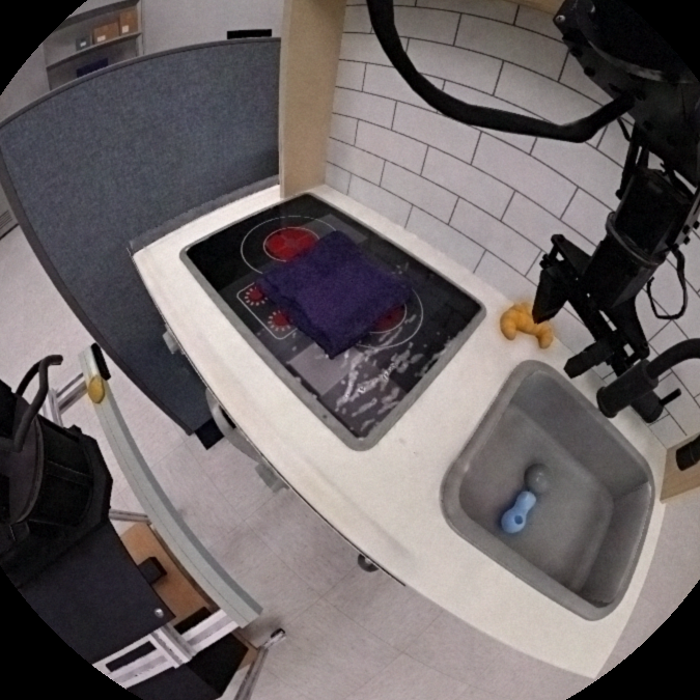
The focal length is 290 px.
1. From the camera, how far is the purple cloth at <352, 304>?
about 22.7 cm
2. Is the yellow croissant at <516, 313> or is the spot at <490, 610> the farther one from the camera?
the yellow croissant at <516, 313>
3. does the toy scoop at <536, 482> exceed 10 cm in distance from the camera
yes
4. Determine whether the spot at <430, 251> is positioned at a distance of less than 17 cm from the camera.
no
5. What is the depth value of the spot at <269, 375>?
about 20.8 cm
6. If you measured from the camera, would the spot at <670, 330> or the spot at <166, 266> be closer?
the spot at <670, 330>
